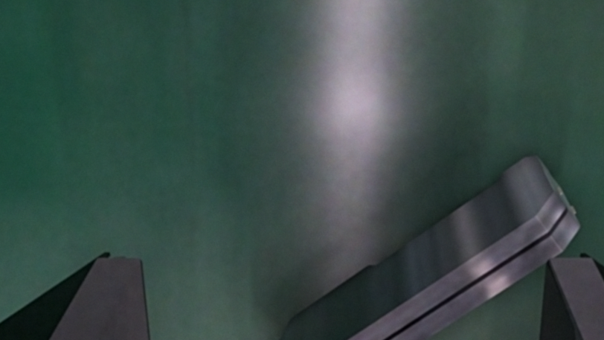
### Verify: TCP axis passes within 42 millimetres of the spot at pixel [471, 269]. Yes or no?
yes

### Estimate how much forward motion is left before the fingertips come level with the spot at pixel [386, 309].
16 millimetres

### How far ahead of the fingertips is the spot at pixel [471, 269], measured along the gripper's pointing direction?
14 millimetres

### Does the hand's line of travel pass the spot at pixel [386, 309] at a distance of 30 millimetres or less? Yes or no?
yes

